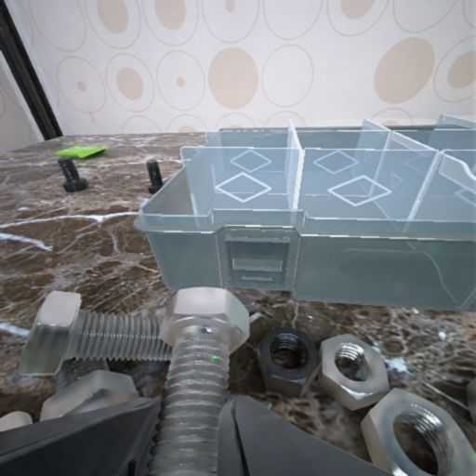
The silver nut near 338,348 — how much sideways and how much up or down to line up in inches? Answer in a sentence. Depth aside, aligning with the silver nut near 338,348 needs a move of 1.9 inches right and 0.3 inches up.
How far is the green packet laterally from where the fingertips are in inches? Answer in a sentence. For the fingers to line up with the green packet, the hand should shift 8.8 inches left.
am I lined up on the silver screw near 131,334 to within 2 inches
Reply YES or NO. YES
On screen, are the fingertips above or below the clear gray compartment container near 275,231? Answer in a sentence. The fingertips appear below the clear gray compartment container near 275,231 in the image.
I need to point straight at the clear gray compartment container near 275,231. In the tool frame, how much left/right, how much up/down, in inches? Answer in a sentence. In gripper coordinates, pointing the fingers straight at the clear gray compartment container near 275,231 calls for a shift of 1.0 inches right and 2.1 inches up.
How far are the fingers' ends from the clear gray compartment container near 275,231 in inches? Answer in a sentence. The distance from the fingertips to the clear gray compartment container near 275,231 is 2.8 inches.
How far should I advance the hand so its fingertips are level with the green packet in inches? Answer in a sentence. Looking down the gripper's axis, the fingertips are behind the green packet by 10.9 inches.
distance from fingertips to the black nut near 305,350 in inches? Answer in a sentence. The separation between the fingertips and the black nut near 305,350 measures 1.9 inches.
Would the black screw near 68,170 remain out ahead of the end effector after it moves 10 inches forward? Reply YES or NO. NO
